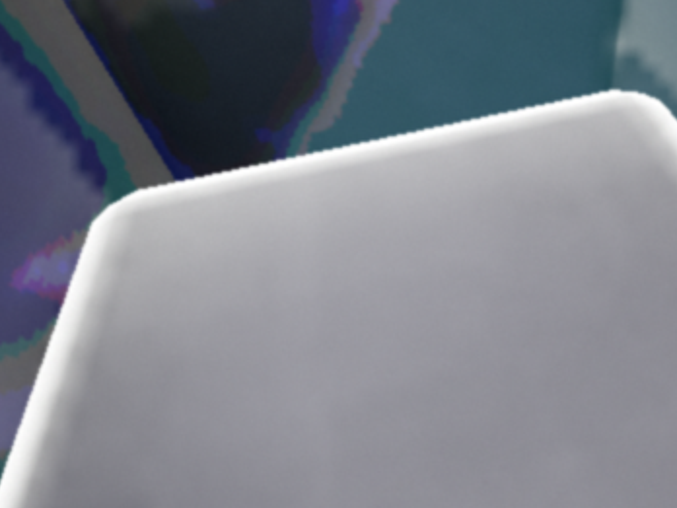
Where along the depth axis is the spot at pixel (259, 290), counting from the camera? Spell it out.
two hundred seventy-nine millimetres

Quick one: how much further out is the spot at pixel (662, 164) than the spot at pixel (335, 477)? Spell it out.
sixty millimetres

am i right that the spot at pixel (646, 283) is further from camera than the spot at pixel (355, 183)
no

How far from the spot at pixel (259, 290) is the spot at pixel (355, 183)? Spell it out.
eighty-three millimetres

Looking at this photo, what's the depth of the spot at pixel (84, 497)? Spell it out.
two hundred thirty millimetres

